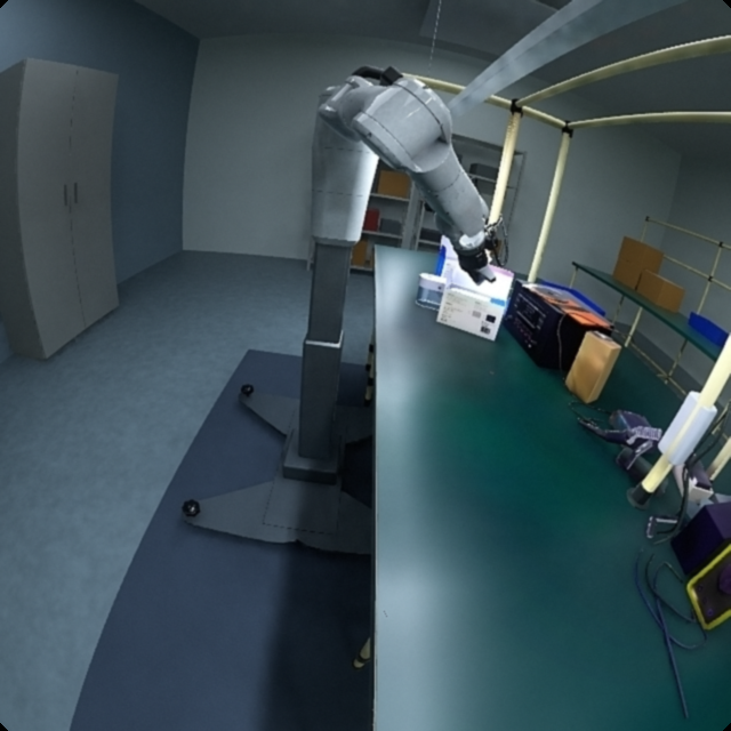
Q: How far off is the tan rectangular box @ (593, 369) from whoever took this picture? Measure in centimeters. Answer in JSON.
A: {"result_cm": 67.5}
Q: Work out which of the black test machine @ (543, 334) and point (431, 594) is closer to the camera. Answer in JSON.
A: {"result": "point (431, 594)"}
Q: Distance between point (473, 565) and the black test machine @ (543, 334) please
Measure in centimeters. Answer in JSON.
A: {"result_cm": 63.8}
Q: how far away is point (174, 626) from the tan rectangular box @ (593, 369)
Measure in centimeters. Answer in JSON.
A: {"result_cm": 132.0}
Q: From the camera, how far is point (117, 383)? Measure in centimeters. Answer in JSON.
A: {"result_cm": 164.4}
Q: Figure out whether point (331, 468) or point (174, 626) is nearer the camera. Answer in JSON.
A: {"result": "point (174, 626)"}
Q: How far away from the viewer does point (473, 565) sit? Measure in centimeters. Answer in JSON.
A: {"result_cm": 34.8}
